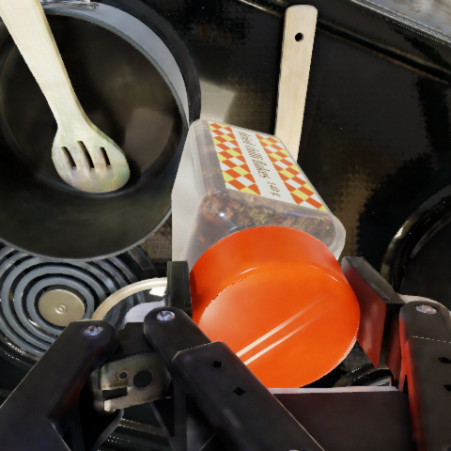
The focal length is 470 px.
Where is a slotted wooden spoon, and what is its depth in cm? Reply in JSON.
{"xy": [48, 69], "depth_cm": 30.3}
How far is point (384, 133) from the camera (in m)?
0.44
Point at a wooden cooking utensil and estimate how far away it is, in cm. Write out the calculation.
Location: (287, 129)
Opposite edges: (279, 80), (307, 83)
Size in pixels = √((307 - 279)² + (83 - 80)²) = 28 px
True size ≈ 2.4 cm
Depth = focal length × true size / size in pixels = 470 × 2.4 / 28 = 40.3 cm
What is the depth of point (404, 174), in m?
0.45
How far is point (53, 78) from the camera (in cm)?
31.0
